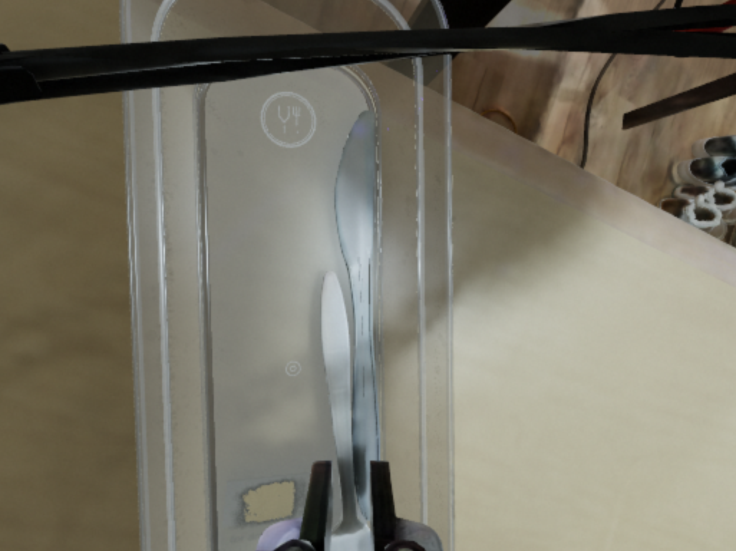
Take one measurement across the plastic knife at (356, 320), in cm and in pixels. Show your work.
Actual span ≈ 15.3 cm
Edges: (353, 125), (360, 510)
Apparent span = √((360 − 353)² + (510 − 125)²) = 385 px
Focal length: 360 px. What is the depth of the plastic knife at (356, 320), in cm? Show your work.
Depth = focal length × actual span / apparent span = 360 × 15.3 / 385 = 14.3 cm
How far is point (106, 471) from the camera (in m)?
0.13
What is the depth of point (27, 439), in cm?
12.5
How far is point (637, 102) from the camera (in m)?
1.12
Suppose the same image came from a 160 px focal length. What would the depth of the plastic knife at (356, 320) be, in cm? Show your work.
Depth = focal length × actual span / apparent span = 160 × 15.3 / 385 = 6.4 cm
